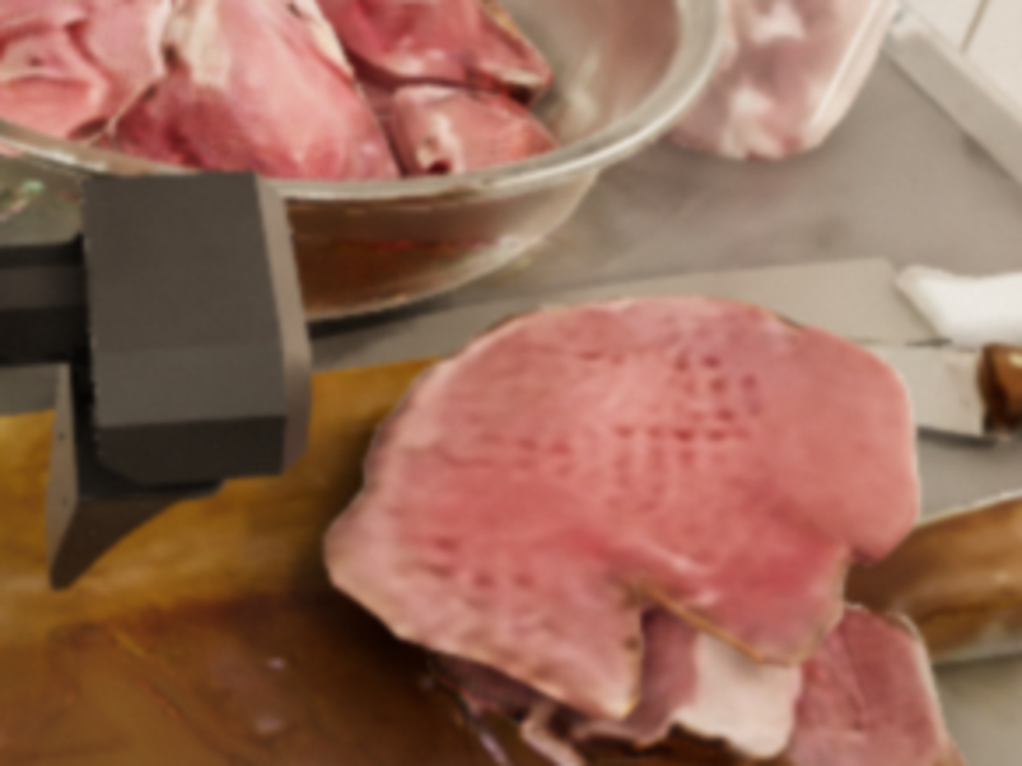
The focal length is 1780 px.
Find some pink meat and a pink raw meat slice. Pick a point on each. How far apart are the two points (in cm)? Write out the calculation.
Pink meat: at (810, 134), depth: about 73.9 cm
Pink raw meat slice: at (512, 445), depth: about 48.1 cm
Offset across the image: about 19.8 cm
Depth offset = 73.9 - 48.1 = 25.8 cm
Distance = sqrt(offset across the image^2 + depth offset^2) = sqrt(19.8^2 + 25.8^2) = 32.5 cm
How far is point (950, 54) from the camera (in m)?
0.81
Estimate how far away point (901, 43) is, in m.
0.82
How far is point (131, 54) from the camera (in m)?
0.54
